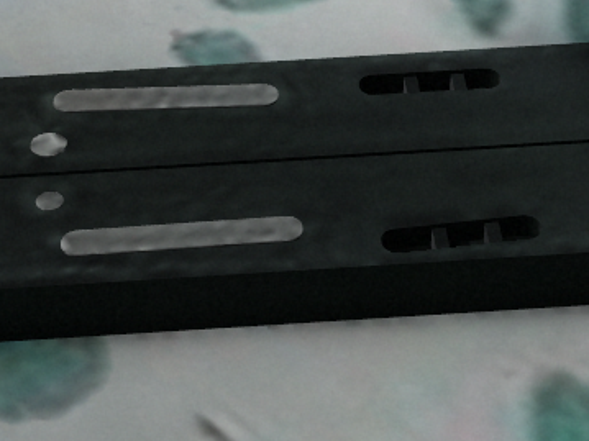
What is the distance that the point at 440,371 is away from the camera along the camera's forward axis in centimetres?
37.4

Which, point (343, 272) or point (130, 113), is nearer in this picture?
point (343, 272)

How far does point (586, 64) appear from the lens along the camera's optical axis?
418mm

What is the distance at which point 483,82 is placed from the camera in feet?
1.376

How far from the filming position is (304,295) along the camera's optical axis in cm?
37.8

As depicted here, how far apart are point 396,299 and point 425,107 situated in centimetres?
4.6

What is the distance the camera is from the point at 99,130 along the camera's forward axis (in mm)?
403

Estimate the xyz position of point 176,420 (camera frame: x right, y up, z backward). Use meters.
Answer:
(-0.021, -0.035, -0.366)

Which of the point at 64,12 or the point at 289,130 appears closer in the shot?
the point at 289,130

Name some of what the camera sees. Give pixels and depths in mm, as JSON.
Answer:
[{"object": "black folded stand", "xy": [266, 174], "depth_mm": 393}]

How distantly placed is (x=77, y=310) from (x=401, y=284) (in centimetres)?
5.8

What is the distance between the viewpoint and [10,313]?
375 millimetres

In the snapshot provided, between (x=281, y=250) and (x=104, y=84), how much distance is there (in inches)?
2.35

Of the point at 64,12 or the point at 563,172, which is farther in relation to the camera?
the point at 64,12

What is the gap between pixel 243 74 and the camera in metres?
0.416

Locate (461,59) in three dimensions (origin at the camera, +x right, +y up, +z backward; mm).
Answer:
(33, 32, -419)

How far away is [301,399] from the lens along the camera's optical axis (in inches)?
14.54

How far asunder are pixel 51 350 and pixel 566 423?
92 mm
